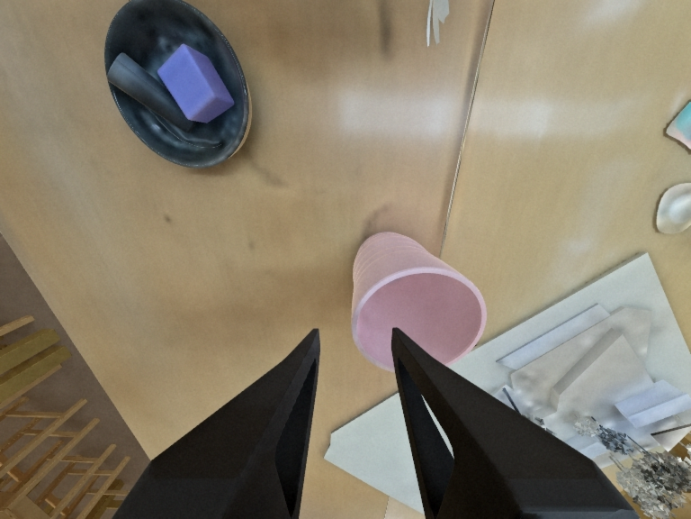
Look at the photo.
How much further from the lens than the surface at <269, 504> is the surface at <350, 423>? Approx. 27.0 centimeters.
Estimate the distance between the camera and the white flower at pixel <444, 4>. Approx. 10.2 centimeters.
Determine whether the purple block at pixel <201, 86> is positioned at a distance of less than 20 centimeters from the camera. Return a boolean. True
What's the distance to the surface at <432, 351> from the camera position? Approx. 14.1 centimeters.
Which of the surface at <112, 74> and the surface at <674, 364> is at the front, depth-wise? The surface at <112, 74>.
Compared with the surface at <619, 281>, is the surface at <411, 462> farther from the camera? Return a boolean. True
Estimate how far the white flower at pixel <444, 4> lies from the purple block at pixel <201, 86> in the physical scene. Approx. 14.5 centimeters.
